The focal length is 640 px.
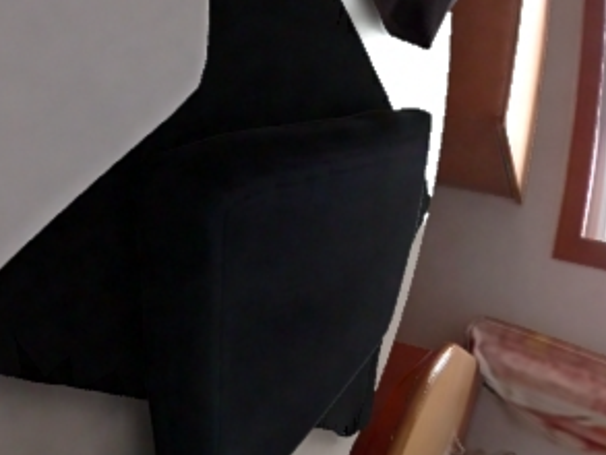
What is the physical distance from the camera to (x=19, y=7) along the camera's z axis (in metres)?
0.13

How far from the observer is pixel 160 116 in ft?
0.58

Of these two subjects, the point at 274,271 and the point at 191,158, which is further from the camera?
the point at 274,271

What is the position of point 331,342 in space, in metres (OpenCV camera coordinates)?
(0.015, 0.058, 0.325)

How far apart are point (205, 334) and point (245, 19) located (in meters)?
0.13

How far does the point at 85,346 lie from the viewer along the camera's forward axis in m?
0.20

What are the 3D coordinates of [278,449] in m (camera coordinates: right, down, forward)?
(-0.011, 0.104, 0.289)

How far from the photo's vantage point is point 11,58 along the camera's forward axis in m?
0.13

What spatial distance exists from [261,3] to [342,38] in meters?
0.09

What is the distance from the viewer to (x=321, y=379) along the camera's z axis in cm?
32.1

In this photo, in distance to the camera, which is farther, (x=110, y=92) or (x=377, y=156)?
(x=377, y=156)

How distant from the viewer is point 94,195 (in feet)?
0.62

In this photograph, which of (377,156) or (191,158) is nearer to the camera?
(191,158)

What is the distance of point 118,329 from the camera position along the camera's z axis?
210mm

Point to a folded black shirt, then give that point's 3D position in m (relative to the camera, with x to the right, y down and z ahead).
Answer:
[247, 282], at (-0.021, 0.020, 0.237)

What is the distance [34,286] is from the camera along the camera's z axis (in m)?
0.17

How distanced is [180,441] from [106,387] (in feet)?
0.13

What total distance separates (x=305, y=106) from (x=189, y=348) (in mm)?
146
